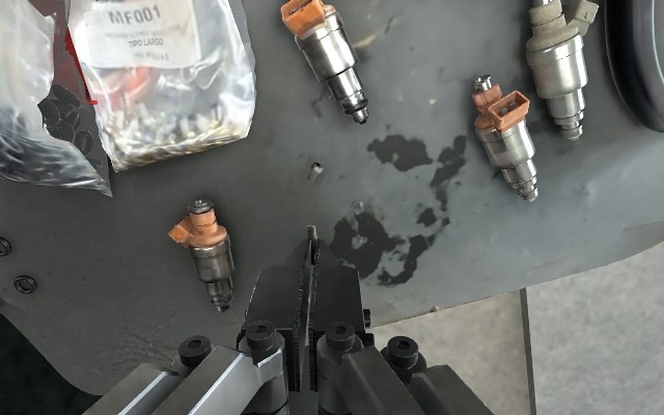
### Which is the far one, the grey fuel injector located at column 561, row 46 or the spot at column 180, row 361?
The grey fuel injector located at column 561, row 46

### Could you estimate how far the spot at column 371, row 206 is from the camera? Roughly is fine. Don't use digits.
Twenty-four centimetres

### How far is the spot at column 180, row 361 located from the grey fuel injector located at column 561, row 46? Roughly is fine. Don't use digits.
Twenty centimetres

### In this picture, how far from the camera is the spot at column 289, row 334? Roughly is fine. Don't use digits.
Nine centimetres

